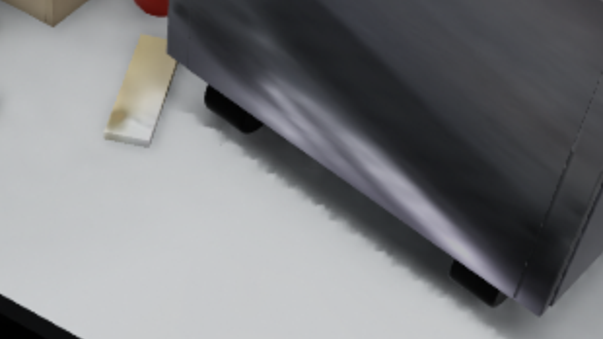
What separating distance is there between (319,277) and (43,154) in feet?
0.81

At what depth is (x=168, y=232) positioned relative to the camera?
98.9 cm

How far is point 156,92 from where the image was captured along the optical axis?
42.65 inches

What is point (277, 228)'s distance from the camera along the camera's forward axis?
1.00 meters

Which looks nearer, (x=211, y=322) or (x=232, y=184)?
(x=211, y=322)

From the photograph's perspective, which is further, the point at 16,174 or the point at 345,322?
the point at 16,174

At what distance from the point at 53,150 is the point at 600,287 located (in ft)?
1.50

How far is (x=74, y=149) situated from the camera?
40.90 inches

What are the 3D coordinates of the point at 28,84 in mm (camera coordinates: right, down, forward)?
(-231, -71, 1084)

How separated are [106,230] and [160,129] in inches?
4.75

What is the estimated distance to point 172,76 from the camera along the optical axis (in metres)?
1.10

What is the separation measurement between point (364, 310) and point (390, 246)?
0.232 ft

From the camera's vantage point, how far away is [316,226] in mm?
1012

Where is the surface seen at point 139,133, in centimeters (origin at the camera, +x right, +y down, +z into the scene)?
(-13.4, -2.9, 104.7)

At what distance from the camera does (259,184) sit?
1.04 metres

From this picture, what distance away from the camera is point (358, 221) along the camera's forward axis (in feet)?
3.35

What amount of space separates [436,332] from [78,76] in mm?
386

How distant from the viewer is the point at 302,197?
3.386ft

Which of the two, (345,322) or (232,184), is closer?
(345,322)

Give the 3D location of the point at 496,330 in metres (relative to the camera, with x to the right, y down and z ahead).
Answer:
(0.151, 0.124, 0.961)

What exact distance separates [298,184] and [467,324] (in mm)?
187
